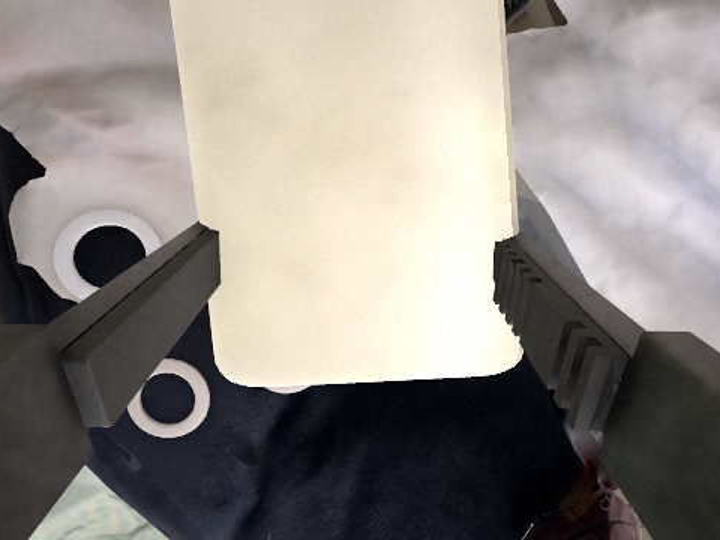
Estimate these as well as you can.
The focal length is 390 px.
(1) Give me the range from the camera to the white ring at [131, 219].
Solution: approx. 239 mm
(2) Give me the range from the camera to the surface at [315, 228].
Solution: approx. 86 mm
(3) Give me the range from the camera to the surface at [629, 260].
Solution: approx. 251 mm
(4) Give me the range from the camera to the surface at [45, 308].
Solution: approx. 273 mm
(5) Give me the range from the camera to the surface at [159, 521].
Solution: approx. 316 mm
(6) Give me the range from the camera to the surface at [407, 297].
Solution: approx. 86 mm
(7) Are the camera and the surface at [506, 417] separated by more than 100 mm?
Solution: yes
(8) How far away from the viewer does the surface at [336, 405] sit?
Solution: approx. 301 mm
